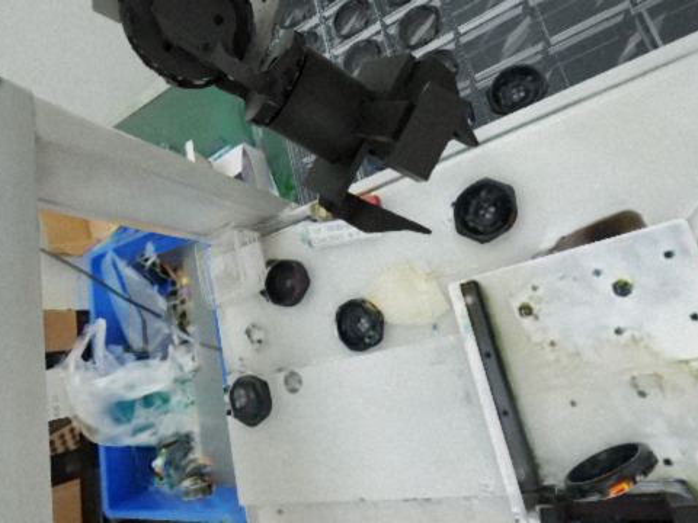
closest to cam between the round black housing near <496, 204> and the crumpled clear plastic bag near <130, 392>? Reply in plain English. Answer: Depth-wise, of the round black housing near <496, 204> and the crumpled clear plastic bag near <130, 392>, the nearer is the round black housing.
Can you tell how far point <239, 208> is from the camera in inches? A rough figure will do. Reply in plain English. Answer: The distance between the lens and point <239, 208> is 17 inches.
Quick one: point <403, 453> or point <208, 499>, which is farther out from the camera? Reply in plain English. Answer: Between point <208, 499> and point <403, 453>, the more distant from the lens is point <208, 499>.
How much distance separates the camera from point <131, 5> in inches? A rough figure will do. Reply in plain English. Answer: Judging by eye, point <131, 5> is 8 inches from the camera.
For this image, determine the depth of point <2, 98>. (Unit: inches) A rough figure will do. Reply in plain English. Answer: Point <2, 98> appears at a camera distance of 9 inches.
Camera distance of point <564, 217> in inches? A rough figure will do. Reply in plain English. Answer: The depth at point <564, 217> is 14 inches.
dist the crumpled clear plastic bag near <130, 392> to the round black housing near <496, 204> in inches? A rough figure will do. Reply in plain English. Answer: From the crumpled clear plastic bag near <130, 392> to the round black housing near <496, 204> it is 22 inches.
